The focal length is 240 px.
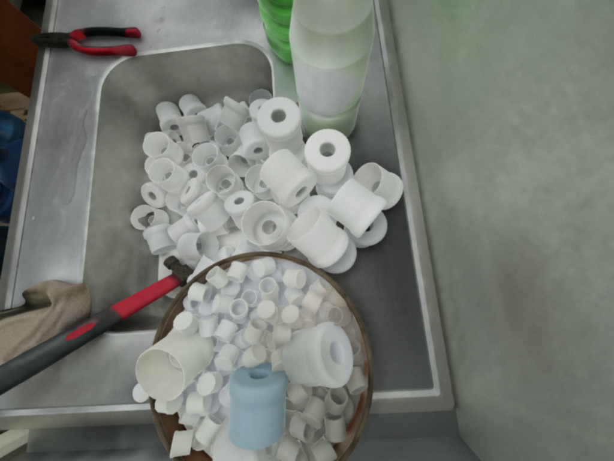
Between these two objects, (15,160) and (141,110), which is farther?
(15,160)

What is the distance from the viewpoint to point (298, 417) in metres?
0.249

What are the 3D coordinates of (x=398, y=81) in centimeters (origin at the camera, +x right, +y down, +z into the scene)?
(16.0, -25.9, 41.4)

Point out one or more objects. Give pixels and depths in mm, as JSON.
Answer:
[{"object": "white cap", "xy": [328, 244], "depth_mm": 265}]

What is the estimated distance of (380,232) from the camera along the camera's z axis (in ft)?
1.051

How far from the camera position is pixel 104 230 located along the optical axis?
0.440 metres

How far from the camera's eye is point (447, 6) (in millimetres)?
269

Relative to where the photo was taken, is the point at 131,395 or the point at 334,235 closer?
the point at 334,235

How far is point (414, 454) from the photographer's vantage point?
294 mm

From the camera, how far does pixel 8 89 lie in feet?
5.225

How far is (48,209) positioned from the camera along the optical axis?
419mm

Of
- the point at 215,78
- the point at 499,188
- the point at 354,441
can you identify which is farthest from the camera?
the point at 215,78

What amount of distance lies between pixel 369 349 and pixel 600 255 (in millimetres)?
192

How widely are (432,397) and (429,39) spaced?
48.2 centimetres

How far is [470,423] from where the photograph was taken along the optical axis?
0.293m

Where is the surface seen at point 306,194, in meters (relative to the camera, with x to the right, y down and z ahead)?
(0.000, -0.050, 0.325)

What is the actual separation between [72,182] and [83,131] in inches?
4.00

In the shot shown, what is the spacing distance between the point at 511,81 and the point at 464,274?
0.194 m
